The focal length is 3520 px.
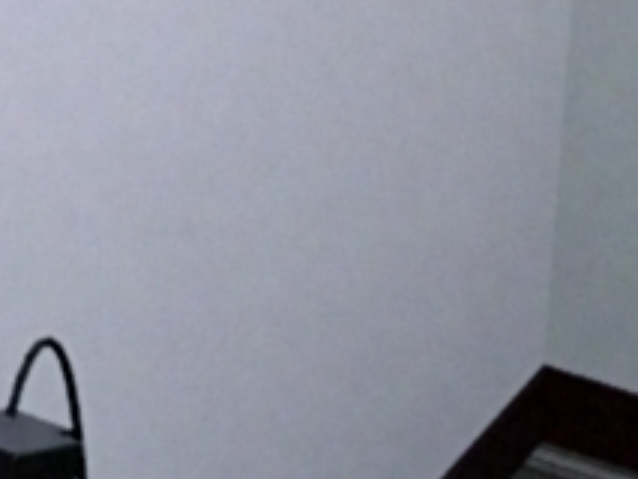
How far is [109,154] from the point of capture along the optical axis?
2.511 m

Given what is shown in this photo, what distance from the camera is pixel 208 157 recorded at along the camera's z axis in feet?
8.722

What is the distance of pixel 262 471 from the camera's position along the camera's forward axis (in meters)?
2.918

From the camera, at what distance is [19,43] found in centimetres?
234.9

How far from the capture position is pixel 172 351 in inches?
106.18

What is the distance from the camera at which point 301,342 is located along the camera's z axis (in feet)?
9.567

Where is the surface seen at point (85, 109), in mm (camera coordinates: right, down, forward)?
(-163, -91, 2460)

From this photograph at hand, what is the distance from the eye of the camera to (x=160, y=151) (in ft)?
8.474

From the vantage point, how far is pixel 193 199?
2.655 m

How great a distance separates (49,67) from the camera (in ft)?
7.861
